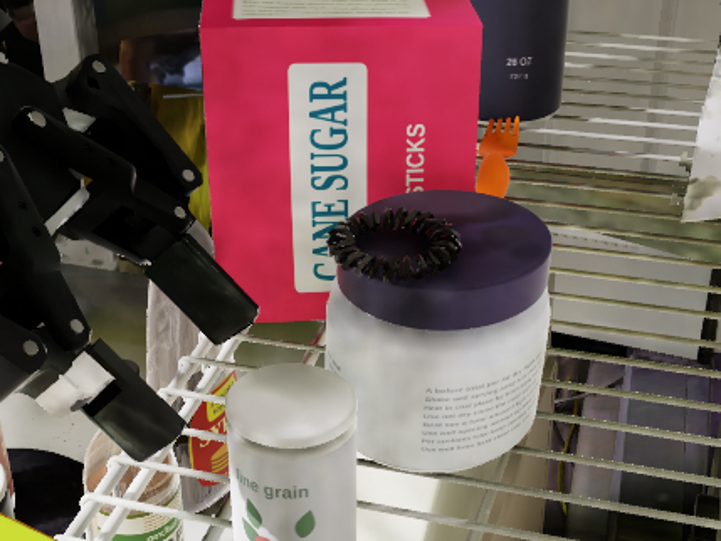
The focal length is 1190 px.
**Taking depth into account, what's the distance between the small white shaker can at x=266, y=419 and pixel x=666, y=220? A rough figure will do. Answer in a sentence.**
Measured in 3D, the distance from the small white shaker can at x=266, y=419 to pixel x=666, y=220 is 44 cm.

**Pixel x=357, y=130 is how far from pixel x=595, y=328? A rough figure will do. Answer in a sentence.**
The Euclidean distance from pixel x=595, y=328 to pixel x=357, y=130 measures 15 cm.

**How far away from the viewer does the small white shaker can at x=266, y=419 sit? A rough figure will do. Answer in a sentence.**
Along the camera's viewing axis, the small white shaker can at x=266, y=419 is 37 cm out.

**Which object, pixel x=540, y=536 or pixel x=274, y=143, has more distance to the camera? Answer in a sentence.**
In terms of distance to the camera, between pixel x=540, y=536 and pixel x=274, y=143 the larger belongs to pixel x=274, y=143.

